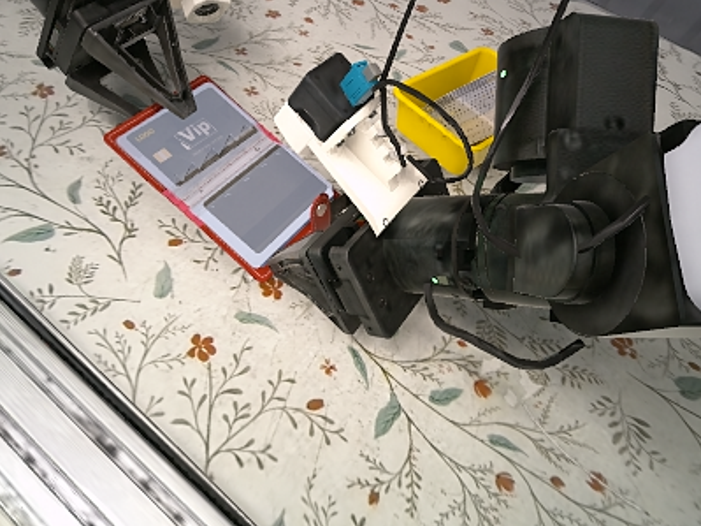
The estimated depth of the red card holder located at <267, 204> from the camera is 38.3cm.
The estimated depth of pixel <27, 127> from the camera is 41.7cm.
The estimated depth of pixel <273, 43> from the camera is 53.8cm.
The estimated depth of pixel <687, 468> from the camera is 34.2cm.
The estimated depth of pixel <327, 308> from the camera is 33.5cm.
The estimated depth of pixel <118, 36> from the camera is 32.7cm.
